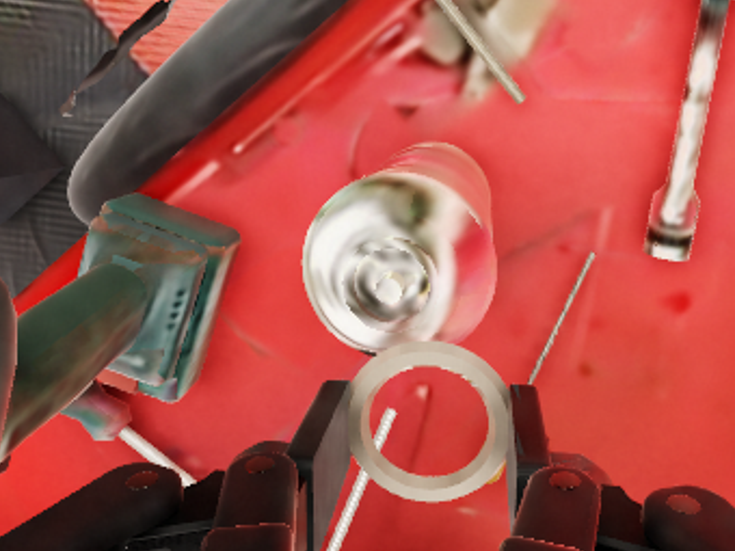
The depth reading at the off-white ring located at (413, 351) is 15.7 centimetres.
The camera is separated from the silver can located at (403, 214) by 20.9 centimetres.
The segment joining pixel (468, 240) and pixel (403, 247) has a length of 2.3 centimetres.
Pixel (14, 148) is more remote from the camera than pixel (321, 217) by 71.2 centimetres.
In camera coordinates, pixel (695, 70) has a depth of 30.4 centimetres.
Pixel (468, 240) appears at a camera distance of 21.3 centimetres.
